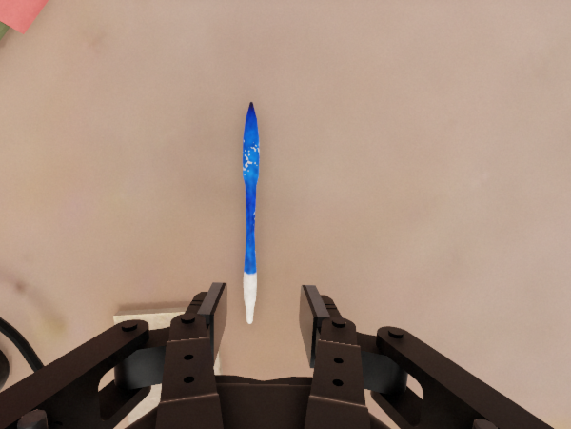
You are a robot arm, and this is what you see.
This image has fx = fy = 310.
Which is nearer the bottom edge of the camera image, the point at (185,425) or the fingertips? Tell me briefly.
The point at (185,425) is nearer the bottom of the camera image than the fingertips.
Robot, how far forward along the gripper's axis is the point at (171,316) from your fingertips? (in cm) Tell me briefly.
Roughly 6.1cm ahead of the tips.
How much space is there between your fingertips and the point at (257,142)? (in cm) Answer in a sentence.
I estimate 10.3cm.
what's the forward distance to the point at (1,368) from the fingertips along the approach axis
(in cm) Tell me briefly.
About 5.9cm along the axis.
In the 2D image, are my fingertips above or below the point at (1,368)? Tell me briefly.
The fingertips appear above the point at (1,368) in the 2D image.
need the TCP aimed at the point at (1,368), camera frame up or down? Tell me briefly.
Down, in the camera frame.
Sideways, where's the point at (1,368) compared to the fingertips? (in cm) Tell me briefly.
Probably 18.7cm to the left.
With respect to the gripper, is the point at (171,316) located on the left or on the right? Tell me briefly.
The point at (171,316)? left.
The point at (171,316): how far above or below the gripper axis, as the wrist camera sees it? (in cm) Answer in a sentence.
Jog 3.5cm down.
